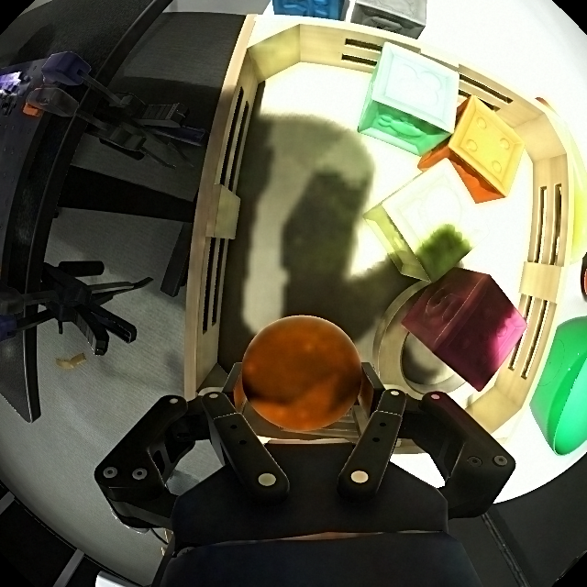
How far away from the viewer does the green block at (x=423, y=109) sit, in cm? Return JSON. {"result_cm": 12.2}
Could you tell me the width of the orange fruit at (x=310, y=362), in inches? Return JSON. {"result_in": 2.5}
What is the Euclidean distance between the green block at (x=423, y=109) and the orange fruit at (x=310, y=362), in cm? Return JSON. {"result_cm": 15.8}
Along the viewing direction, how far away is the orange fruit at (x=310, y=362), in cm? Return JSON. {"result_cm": 12.2}
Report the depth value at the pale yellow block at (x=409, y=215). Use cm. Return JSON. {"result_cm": 13.3}
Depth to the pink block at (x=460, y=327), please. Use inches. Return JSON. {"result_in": 4.9}
